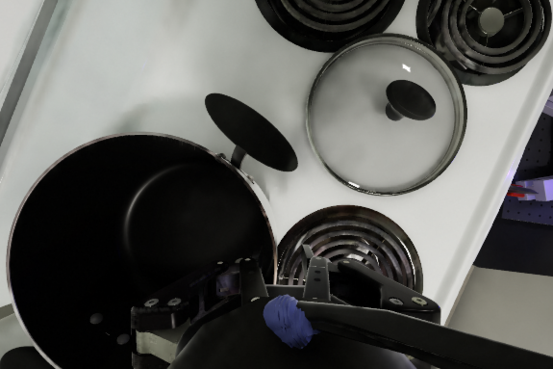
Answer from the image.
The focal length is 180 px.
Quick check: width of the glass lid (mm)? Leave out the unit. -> 232
